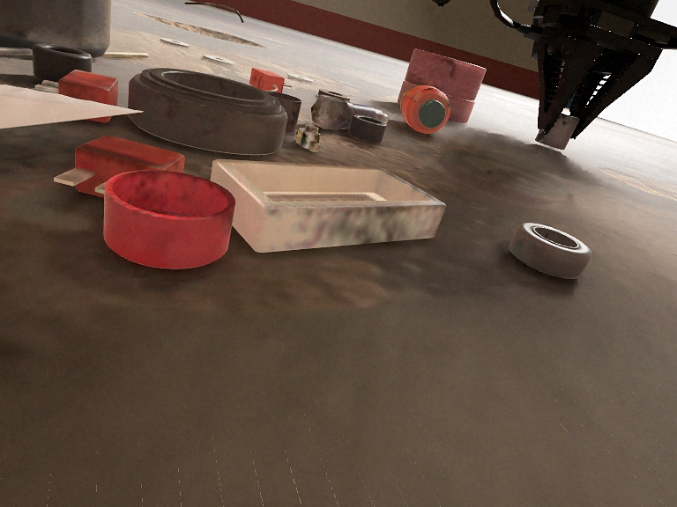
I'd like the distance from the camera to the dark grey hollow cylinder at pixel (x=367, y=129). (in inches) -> About 8.6 inches
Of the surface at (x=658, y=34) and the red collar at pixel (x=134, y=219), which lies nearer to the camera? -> The red collar at pixel (x=134, y=219)
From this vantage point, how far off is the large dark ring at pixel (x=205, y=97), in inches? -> About 5.5 inches
